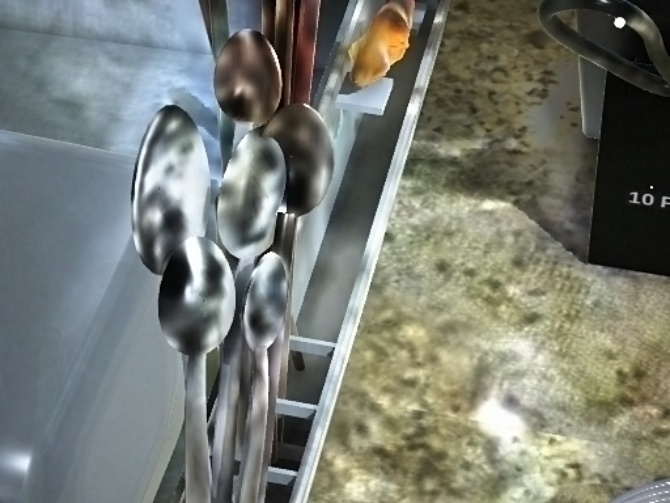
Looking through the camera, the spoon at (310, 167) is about 28.3in away.
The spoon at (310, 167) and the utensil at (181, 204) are 1.9in apart.
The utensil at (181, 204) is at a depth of 28.1in.
